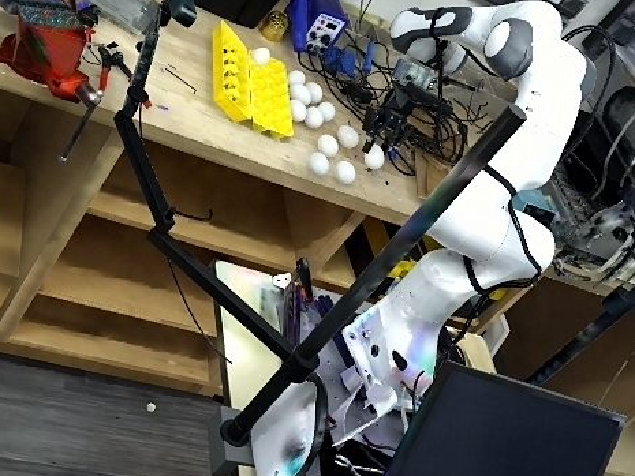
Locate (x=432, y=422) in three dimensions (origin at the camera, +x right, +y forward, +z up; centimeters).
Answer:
(16.7, 138.9, -26.8)

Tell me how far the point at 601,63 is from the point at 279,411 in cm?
181.5

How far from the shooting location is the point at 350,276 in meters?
2.495

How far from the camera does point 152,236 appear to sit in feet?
4.618

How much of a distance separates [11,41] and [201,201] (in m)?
0.680

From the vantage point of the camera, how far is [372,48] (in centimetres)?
259.0

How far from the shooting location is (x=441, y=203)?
120.7 centimetres

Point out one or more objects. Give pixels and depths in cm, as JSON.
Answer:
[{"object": "grey flat rectangle", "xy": [129, 10], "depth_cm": 212.9}, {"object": "yellow egg carton", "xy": [273, 102], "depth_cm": 222.6}, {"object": "red handled pliers", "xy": [105, 57], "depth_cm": 198.0}]

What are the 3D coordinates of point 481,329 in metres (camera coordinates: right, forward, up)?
(0.461, 2.684, -0.257)

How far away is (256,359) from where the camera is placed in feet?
5.495

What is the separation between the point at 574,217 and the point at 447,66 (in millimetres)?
688

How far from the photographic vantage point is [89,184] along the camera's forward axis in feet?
6.736

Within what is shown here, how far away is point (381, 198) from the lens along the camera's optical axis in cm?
223.2

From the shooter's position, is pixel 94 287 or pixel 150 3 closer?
pixel 150 3

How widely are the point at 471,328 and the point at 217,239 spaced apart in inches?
32.83

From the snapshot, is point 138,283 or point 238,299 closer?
point 238,299

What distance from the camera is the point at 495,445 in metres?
1.444

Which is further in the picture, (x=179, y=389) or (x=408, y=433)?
(x=179, y=389)
